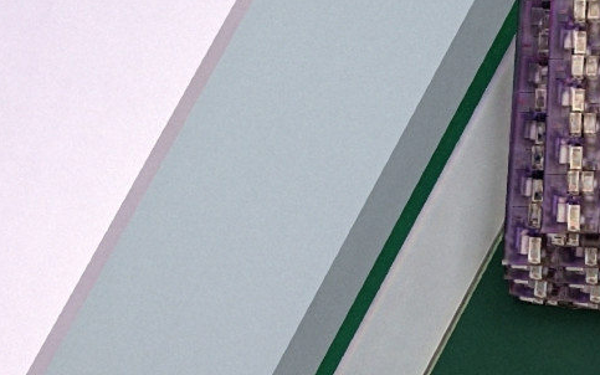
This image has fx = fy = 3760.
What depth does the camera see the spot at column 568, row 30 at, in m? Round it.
1.8 m
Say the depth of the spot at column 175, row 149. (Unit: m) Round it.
0.8 m
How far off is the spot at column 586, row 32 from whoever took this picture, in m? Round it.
1.7 m
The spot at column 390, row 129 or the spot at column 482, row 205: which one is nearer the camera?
the spot at column 390, row 129
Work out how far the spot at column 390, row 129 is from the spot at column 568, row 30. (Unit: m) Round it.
1.0 m
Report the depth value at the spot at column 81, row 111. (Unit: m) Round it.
1.3 m
